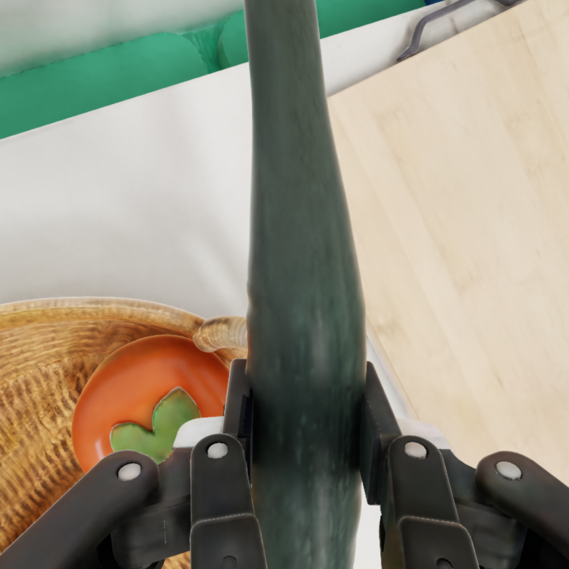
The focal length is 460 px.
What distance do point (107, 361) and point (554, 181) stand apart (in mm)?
347

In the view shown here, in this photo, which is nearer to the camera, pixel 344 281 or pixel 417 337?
pixel 344 281

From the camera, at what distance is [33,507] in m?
0.28

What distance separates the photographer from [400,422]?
12.4 centimetres

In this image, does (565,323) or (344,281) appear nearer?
(344,281)

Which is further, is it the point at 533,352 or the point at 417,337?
the point at 533,352

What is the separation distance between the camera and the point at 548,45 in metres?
0.35

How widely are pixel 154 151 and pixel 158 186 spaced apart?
2.3 cm

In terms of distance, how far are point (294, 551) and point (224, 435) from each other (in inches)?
1.86

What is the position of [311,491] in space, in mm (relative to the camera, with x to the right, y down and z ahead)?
(7, 55, 126)

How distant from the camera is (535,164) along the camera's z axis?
0.36m

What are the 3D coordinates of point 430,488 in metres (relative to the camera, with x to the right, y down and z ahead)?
(0.029, 0.041, 0.097)

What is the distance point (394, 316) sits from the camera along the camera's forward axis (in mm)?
328

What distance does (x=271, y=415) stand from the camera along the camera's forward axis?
0.410 ft

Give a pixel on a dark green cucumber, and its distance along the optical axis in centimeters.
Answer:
(290,205), 11.9 centimeters

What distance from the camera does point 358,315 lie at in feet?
0.41

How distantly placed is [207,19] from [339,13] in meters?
0.16

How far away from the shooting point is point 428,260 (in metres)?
0.33
